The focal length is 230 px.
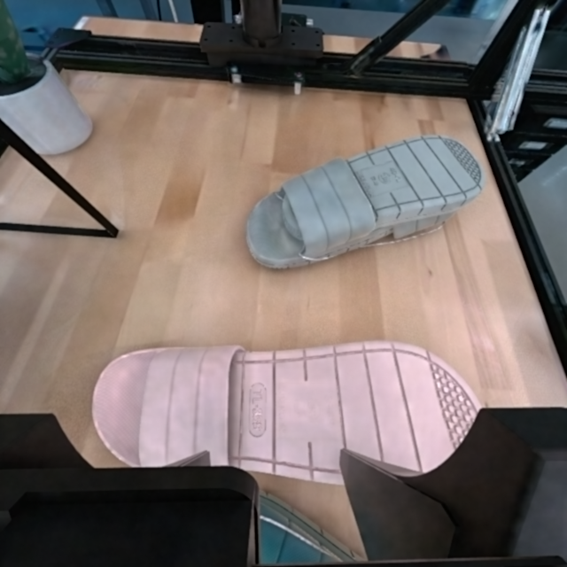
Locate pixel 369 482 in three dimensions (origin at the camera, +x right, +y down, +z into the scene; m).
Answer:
(0.035, 0.080, 0.093)

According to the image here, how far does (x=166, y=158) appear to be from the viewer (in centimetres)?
33.8

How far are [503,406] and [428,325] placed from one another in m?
0.098

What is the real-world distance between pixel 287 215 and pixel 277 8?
0.333 metres

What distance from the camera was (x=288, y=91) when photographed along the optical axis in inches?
15.94

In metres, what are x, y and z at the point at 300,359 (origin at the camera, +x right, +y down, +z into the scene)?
(0.014, 0.061, 0.187)

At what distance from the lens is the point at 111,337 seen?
9.54 inches

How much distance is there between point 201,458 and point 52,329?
242 mm

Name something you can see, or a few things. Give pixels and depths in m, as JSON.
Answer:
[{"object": "grey slipper", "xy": [324, 208], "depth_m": 0.240}]

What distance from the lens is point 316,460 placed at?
159 millimetres

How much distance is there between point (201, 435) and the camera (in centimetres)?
16.2

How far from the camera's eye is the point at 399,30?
13.43 inches

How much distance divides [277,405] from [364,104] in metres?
0.479

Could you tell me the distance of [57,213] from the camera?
0.974ft

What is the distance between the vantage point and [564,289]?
3.985 feet

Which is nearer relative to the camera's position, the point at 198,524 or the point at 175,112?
the point at 198,524

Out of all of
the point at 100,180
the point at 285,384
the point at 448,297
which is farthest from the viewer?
the point at 100,180
